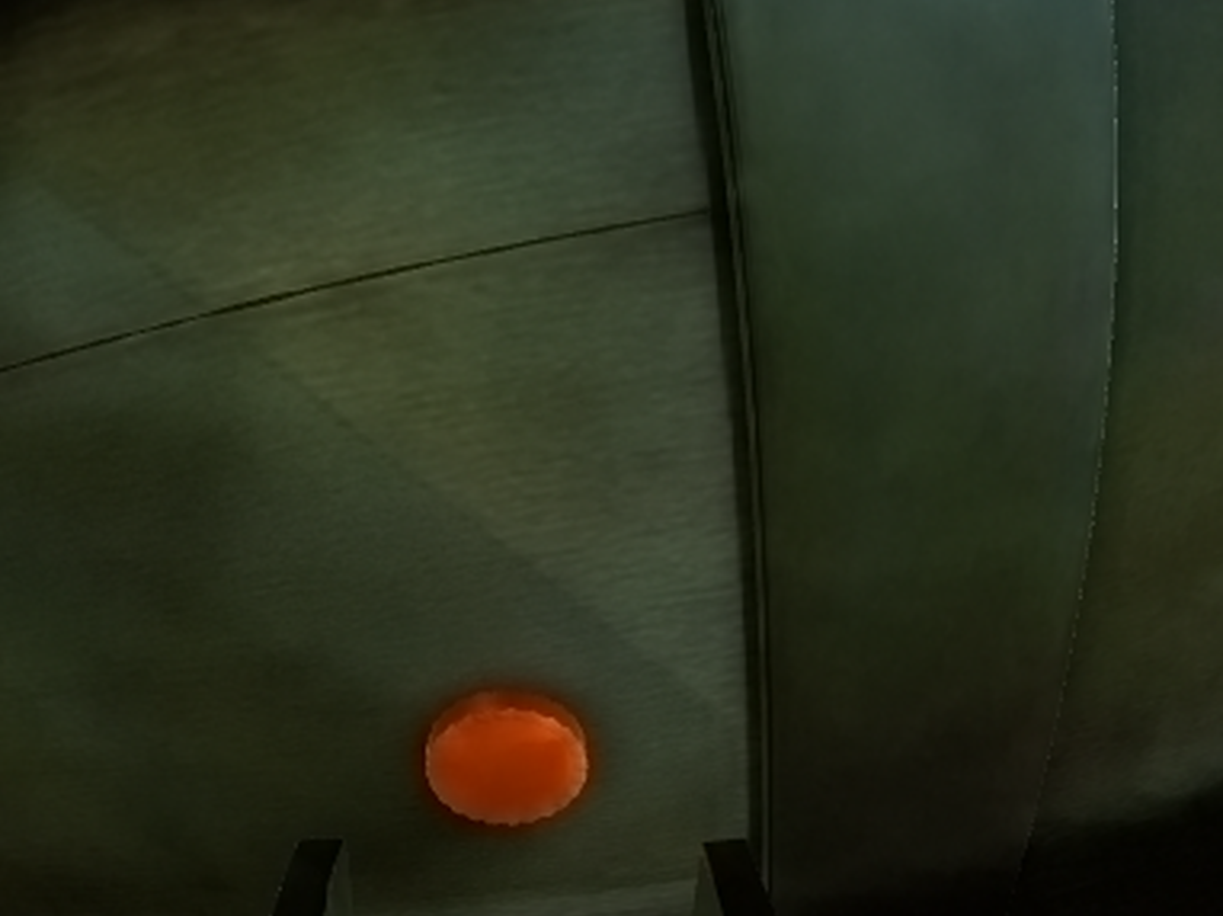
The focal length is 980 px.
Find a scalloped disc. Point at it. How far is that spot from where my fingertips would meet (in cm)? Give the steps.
Where the fingertips would meet: at (523, 881), depth ≈ 14.4 cm
Scalloped disc: at (533, 757), depth ≈ 18.6 cm
Ahead = object depth - fingertip depth = 18.6 - 14.4 = 4.2 cm
Right of the fingertips ≈ 0.2 cm
Down from the fingertips ≈ -0.8 cm
Distance = √(ahead² + right² + down²) = √(4.2² + 0.2² + (-0.8)²) = 4.3 cm
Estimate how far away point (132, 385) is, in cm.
15.7
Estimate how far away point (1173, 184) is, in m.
0.141
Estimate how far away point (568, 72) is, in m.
0.135
